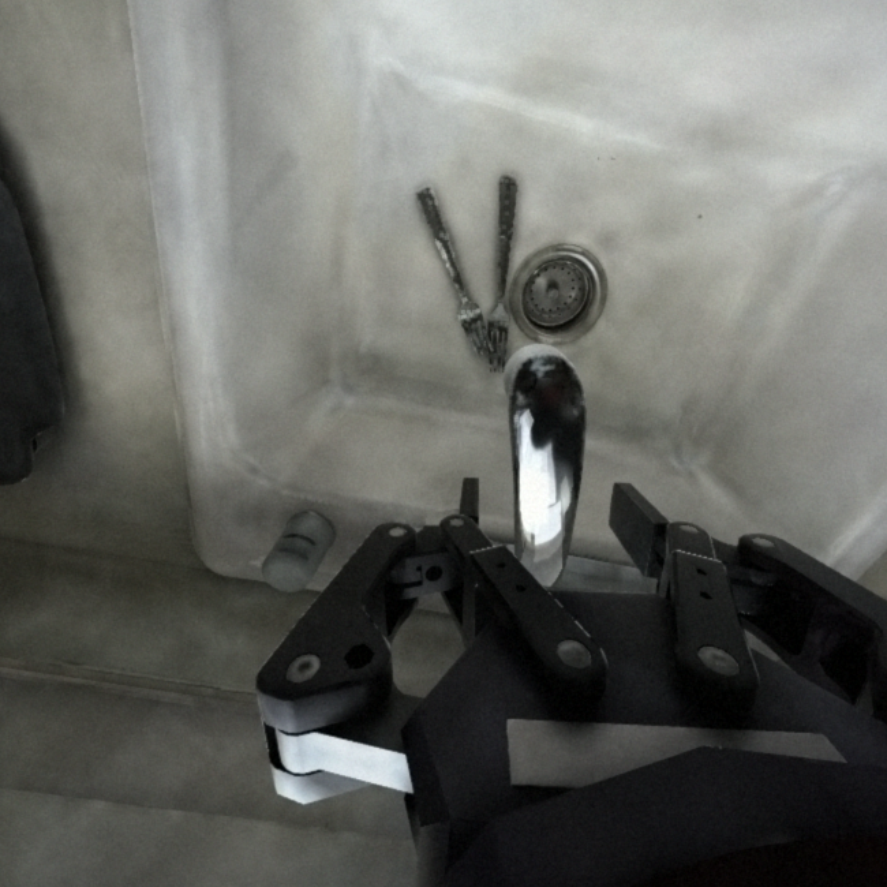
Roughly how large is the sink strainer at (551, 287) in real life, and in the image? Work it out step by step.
Real span ≈ 7.5 cm
Opposite edges: (535, 271), (577, 313)
Span in the image = √((577 − 535)² + (313 − 271)²) = 59 px
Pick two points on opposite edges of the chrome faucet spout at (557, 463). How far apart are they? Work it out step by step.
Real span ≈ 2.5 cm
Opposite edges: (513, 467), (582, 462)
Span in the image = √((582 − 513)² + (467 − 462)²) = 69 px
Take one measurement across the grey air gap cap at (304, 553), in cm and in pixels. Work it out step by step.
Real span ≈ 4.0 cm
Opposite edges: (278, 538), (320, 563)
Span in the image = √((320 − 278)² + (563 − 538)²) = 49 px
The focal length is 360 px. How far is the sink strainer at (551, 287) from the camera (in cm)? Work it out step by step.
Depth = focal length × real span ÷ span in the image = 360 × 7.5 ÷ 59 = 45.8 cm
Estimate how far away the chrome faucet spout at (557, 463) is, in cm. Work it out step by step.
Depth = focal length × real span ÷ span in the image = 360 × 2.5 ÷ 69 = 13.0 cm
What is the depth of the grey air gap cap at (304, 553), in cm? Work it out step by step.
Depth = focal length × real span ÷ span in the image = 360 × 4.0 ÷ 49 = 29.4 cm
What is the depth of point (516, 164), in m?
0.371
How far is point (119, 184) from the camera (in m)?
0.231
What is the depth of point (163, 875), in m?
0.218
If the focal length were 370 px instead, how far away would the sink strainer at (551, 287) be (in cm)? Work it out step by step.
Depth = focal length × real span ÷ span in the image = 370 × 7.5 ÷ 59 = 47.0 cm
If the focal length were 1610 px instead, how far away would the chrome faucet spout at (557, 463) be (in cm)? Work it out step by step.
Depth = focal length × real span ÷ span in the image = 1610 × 2.5 ÷ 69 = 58.3 cm
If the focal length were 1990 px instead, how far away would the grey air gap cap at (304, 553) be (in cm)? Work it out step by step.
Depth = focal length × real span ÷ span in the image = 1990 × 4.0 ÷ 49 = 162.4 cm
